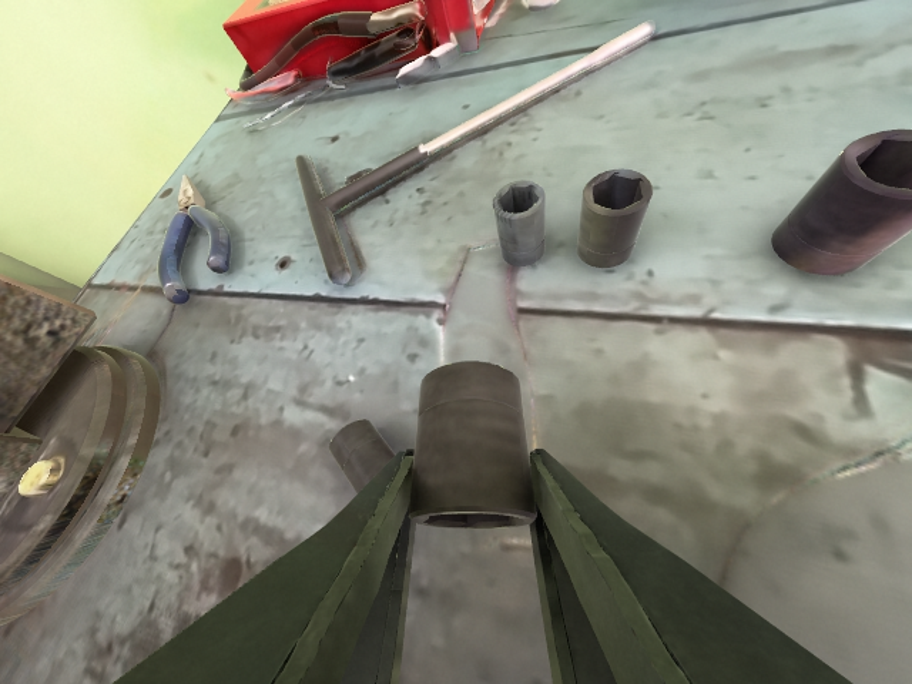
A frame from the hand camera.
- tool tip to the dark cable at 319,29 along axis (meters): 0.325
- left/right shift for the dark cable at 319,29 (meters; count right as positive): -0.144
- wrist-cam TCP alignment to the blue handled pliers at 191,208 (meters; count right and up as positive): -0.245, +0.064
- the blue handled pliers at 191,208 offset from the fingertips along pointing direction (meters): 0.227
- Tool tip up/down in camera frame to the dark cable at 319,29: up
